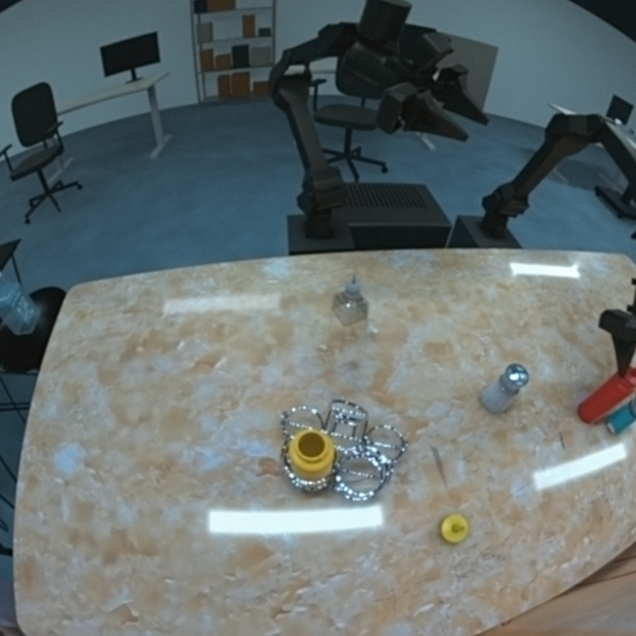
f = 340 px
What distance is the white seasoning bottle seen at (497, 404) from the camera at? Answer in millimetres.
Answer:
448 mm
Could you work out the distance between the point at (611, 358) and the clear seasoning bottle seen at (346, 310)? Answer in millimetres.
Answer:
594 mm
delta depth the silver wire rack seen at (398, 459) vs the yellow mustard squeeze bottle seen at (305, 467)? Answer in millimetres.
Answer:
100 mm
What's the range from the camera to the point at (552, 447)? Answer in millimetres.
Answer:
422 mm
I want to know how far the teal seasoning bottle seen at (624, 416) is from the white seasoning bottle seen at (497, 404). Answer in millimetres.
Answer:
262 mm
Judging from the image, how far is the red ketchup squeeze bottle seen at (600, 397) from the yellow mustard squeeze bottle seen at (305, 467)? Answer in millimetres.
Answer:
475 mm
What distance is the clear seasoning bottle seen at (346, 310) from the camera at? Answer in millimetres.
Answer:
467 mm
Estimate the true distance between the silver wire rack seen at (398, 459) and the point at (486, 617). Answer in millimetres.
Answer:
261 mm
